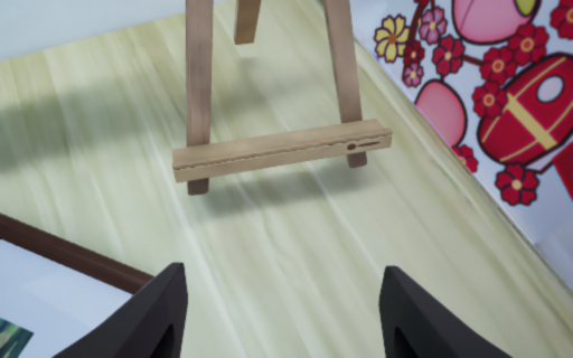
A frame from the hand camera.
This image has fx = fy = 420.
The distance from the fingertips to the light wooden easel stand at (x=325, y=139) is 237mm.
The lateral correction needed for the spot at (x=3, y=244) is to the left.
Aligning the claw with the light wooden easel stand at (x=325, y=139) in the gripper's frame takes 33mm right and 67mm down.
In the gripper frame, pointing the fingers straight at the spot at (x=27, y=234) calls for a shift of 223mm left and 148mm down.
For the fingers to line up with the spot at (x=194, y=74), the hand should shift 67mm left.
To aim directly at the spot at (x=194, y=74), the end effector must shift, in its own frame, down.
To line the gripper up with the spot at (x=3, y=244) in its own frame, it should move 246mm left and 159mm down.
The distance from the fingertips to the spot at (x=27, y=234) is 338mm.
